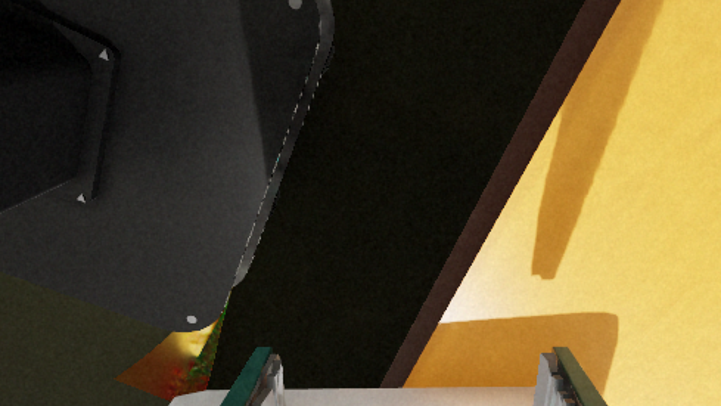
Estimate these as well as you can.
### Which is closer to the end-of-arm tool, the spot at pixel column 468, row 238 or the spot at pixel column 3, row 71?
spot at pixel column 468, row 238

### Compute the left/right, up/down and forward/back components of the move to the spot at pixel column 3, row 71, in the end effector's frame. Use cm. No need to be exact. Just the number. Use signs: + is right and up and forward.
[-31, 7, 27]

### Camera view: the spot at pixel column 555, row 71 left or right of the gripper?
right

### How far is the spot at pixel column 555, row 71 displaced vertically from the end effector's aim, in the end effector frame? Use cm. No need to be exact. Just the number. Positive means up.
8

